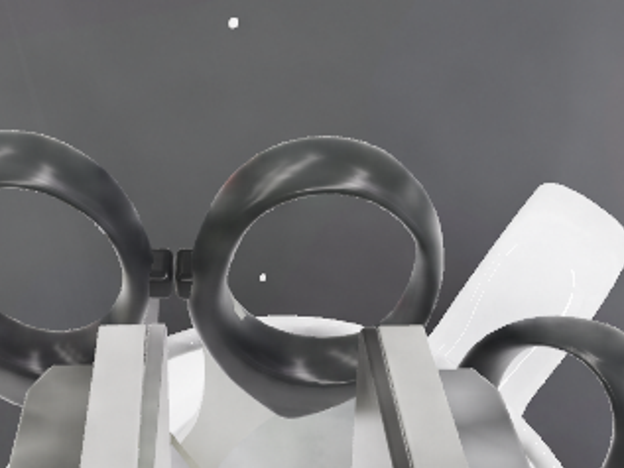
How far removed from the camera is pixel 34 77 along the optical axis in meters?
0.30

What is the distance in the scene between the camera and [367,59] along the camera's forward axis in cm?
29.6

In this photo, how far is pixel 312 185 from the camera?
0.14m

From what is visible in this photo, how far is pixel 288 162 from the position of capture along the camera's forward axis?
5.76 inches

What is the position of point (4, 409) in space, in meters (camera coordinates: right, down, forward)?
(-0.064, 0.037, 0.288)

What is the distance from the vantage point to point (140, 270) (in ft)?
0.51

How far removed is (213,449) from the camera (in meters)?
0.20

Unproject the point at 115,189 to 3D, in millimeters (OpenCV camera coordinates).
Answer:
(-22, -5, 151)

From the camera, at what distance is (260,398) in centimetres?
18.0

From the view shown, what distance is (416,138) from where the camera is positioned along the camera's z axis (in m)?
0.29

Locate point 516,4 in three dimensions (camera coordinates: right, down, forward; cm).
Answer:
(4.2, -4.8, 29.6)

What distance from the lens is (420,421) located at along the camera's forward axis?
0.13 metres
